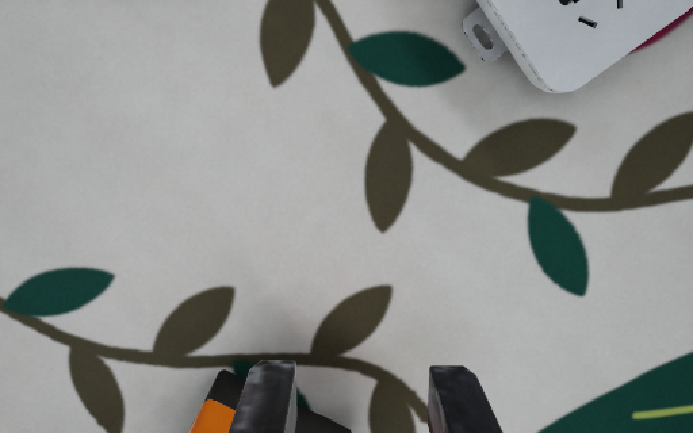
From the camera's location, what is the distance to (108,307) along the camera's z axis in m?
0.280

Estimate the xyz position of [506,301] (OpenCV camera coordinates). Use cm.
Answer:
(7.3, 3.9, 28.0)

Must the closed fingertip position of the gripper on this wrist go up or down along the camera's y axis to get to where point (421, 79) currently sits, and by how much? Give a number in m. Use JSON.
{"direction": "up", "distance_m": 0.102}

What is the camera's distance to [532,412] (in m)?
0.293

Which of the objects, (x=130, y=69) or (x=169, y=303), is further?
(x=169, y=303)

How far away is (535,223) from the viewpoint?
10.73 inches

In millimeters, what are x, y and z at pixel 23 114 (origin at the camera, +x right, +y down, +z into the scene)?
(-137, -43, 261)

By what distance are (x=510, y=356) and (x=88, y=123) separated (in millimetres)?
215

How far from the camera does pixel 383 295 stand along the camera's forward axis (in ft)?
0.914

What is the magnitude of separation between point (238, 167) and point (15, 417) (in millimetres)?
163

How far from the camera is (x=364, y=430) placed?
0.295m

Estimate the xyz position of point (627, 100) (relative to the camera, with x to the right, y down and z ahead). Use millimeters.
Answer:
(119, -49, 261)

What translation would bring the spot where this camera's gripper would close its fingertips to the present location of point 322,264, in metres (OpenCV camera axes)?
(-0.015, -0.023, 0.119)

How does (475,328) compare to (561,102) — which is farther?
(475,328)

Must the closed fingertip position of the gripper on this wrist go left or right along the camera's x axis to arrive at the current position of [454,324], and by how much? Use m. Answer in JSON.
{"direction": "right", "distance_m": 0.045}

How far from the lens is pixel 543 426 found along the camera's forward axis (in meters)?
0.295

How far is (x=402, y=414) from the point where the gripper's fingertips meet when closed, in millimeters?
147

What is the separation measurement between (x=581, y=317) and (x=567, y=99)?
0.325 ft

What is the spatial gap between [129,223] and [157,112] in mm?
51

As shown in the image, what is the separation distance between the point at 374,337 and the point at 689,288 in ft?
0.475

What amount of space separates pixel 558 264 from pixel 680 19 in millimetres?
114

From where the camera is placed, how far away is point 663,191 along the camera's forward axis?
27.0cm

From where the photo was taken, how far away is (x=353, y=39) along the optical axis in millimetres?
254

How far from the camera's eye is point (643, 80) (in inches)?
10.19

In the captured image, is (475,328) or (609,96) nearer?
(609,96)
